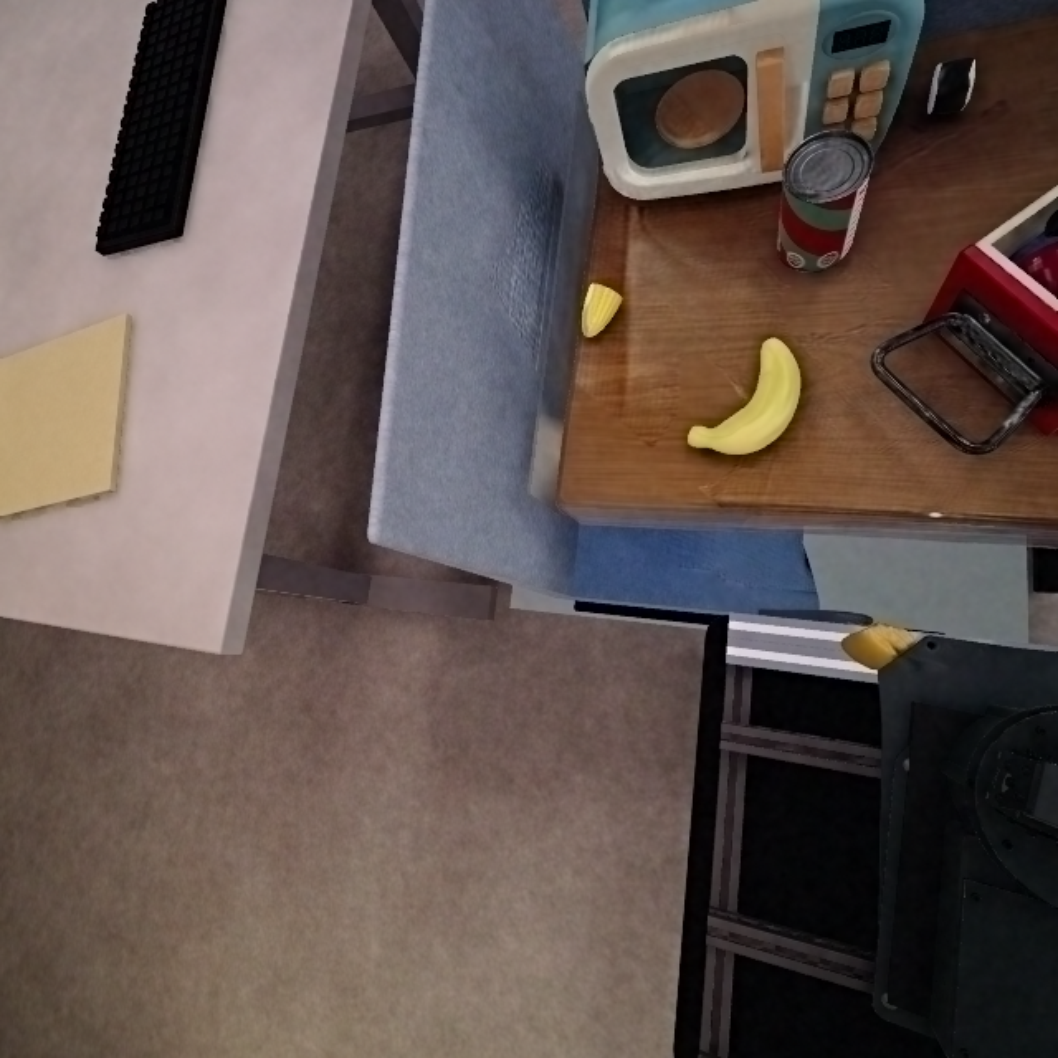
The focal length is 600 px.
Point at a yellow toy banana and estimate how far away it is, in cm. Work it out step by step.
Location: (777, 389)
Opposite edges: (719, 451), (794, 361)
Apparent span = sqrt((794 - 719)^2 + (451 - 361)^2) = 117 px
True span ≈ 8.6 cm
Depth = focal length * true span / apparent span = 600 * 8.6 / 117 = 44.1 cm
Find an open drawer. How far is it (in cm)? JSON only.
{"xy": [1015, 352], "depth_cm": 37.5}
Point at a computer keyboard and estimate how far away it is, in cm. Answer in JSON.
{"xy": [141, 214], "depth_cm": 68.5}
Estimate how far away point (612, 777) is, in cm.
108.7
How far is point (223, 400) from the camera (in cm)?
60.0
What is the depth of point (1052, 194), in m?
0.35
